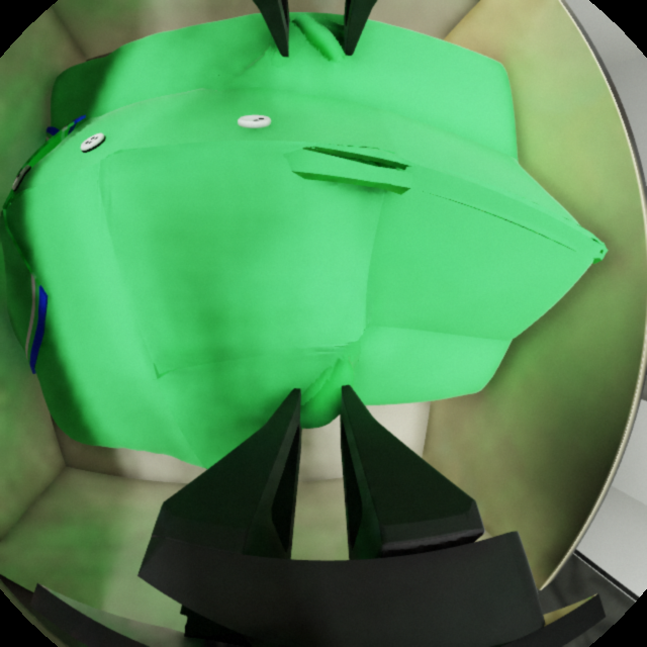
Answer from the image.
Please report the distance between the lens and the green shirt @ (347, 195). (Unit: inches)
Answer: 3 inches
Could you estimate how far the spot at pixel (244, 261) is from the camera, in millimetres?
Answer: 86 millimetres
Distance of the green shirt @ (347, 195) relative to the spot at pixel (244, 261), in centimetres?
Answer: 4 centimetres
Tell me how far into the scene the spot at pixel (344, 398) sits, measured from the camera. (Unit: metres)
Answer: 0.09 metres
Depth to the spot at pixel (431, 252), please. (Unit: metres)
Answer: 0.09 metres
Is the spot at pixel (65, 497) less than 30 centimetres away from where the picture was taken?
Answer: Yes
